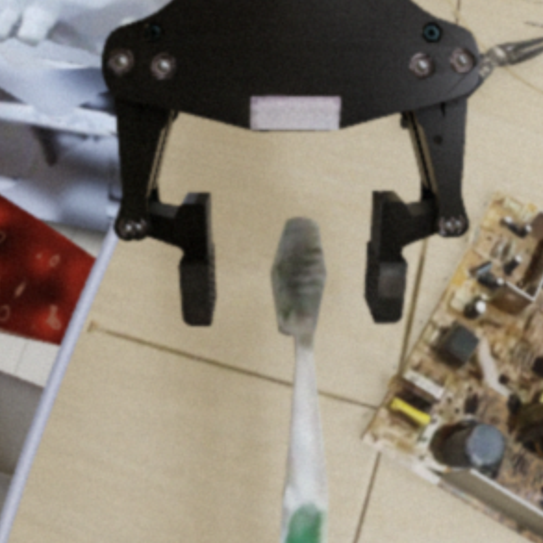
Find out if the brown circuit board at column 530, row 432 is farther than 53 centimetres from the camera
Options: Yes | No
No

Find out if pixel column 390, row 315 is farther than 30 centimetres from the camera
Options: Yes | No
No

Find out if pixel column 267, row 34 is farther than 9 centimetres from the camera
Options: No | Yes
Yes

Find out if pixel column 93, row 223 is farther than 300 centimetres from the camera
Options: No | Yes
No

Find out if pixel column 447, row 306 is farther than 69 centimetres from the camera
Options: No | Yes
No

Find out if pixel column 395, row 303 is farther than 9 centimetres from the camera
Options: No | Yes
Yes

